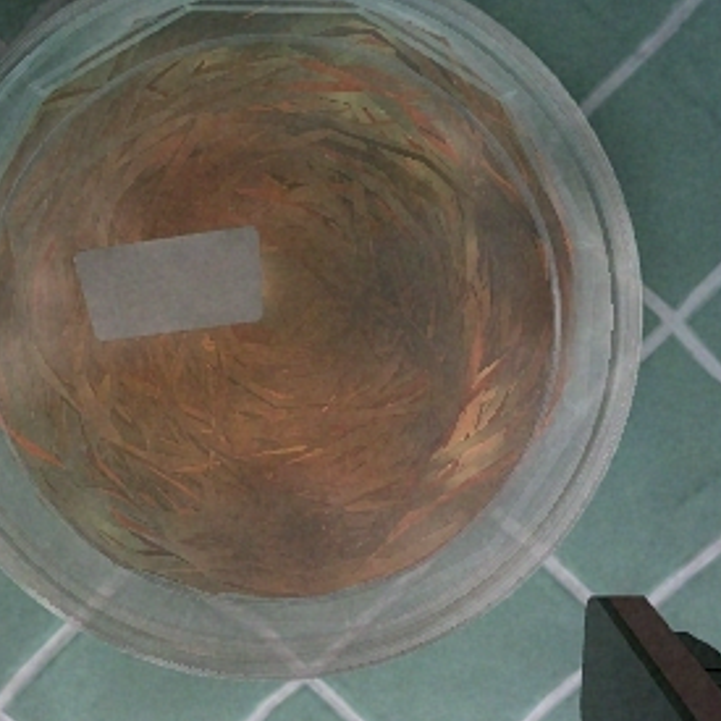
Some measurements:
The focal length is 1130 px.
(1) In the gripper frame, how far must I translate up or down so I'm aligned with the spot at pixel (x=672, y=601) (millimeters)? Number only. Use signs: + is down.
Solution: 14
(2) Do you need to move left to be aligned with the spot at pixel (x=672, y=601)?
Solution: Nope.
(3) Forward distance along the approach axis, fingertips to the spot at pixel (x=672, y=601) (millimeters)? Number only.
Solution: 47
